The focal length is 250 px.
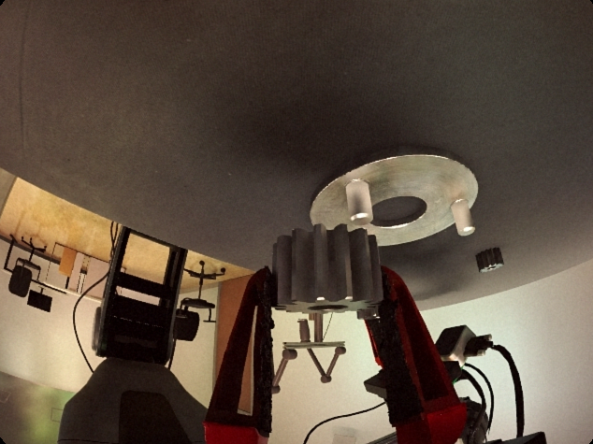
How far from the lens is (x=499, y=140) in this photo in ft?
0.388

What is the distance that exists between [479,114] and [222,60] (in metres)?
0.133

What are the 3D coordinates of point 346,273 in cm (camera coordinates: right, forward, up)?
(1.5, 7.5, -1.6)

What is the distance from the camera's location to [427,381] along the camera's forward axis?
0.208 feet

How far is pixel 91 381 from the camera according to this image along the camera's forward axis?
26.5 cm

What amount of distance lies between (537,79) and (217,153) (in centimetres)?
19.0

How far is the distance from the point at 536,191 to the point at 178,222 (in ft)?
1.134

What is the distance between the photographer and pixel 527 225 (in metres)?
0.225

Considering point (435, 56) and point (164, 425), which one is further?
point (164, 425)

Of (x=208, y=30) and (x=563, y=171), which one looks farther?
(x=563, y=171)

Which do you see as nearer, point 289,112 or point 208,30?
point 208,30

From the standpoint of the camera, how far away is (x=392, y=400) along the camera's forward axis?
2.66 inches

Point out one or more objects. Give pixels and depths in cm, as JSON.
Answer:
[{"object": "silver carrier plate", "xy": [436, 178], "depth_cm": 14.6}, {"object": "metal gear", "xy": [349, 269], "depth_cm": 7.6}]

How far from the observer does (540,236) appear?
25.6 cm

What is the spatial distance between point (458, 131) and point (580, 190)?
221 mm

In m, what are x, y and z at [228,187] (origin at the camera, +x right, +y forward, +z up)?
(-0.048, 0.173, 0.024)

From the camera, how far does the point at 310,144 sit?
0.447 feet

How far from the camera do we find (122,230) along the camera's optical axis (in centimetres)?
44.8
